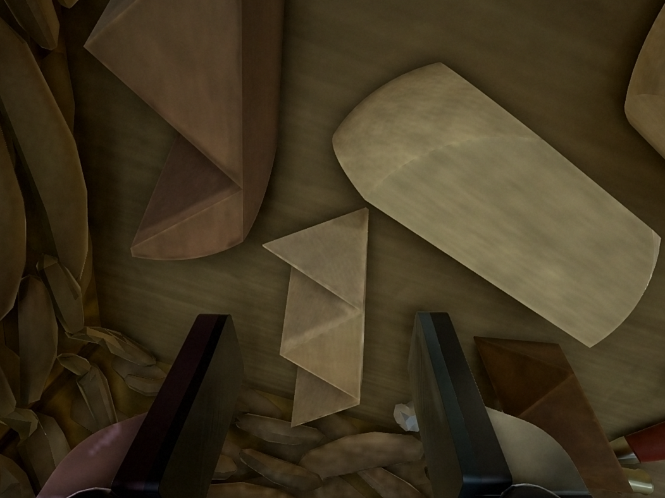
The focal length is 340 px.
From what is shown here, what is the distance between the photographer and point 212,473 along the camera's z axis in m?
0.07

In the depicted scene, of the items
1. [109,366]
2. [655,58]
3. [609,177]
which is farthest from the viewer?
[109,366]

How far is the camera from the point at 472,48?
62mm

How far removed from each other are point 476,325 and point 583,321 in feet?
0.11

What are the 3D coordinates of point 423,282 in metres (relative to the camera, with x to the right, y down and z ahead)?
(0.025, 0.009, 0.091)

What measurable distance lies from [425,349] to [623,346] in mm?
68

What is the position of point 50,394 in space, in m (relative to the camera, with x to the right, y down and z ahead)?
(-0.083, 0.043, 0.102)

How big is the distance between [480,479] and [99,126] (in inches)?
3.99

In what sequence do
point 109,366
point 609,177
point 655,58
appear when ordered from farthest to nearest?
1. point 109,366
2. point 609,177
3. point 655,58

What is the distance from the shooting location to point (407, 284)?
0.09 m

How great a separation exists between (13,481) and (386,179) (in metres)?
0.11

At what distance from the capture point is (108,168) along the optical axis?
0.280 ft

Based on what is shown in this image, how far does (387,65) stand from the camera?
2.57 inches

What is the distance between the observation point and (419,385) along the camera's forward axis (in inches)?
2.92

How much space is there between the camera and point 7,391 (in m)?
0.07

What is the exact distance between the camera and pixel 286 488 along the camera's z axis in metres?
0.10

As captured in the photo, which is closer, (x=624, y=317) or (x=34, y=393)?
(x=624, y=317)

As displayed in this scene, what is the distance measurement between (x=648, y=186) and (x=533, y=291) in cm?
3.7

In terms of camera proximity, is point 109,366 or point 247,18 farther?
point 109,366

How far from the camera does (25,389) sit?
0.262ft

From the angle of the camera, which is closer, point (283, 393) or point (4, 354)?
point (4, 354)

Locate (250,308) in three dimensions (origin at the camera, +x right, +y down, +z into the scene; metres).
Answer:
(-0.025, 0.018, 0.104)

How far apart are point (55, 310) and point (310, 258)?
62 millimetres
